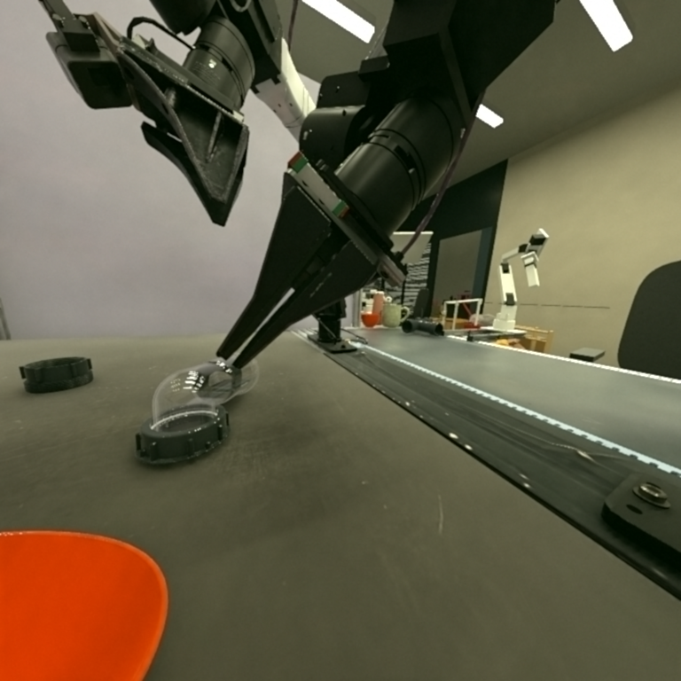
**Tell me which of the dark grey pipe ring located at column 74, row 376 and the dark grey pipe tee located at column 421, row 324 sits nearer to the lens.
a. the dark grey pipe tee
b. the dark grey pipe ring**
b

**Along the viewing direction, how far away is the point at column 296, row 475?
a. 0.11 m
b. 0.07 m
c. 0.16 m**
c

**Depth to the point at column 177, row 348, please.
a. 0.23 m
b. 0.50 m
c. 0.11 m
d. 0.05 m**
b

**The point at column 296, row 475 is how far from the dark grey pipe tee located at column 421, row 324?
a. 0.79 m
b. 1.29 m**
a

**I want the one farther from the camera, the point at column 517, row 55 or the green mug located at column 387, row 315.
a. the green mug located at column 387, row 315
b. the point at column 517, row 55**
a

**Range to the point at column 495, row 348?
a. 1.33 m
b. 0.31 m
c. 0.15 m
d. 0.64 m**
d

**farther from camera: the point at column 58, row 661 than the point at column 367, row 552?
a. Yes
b. No**
b

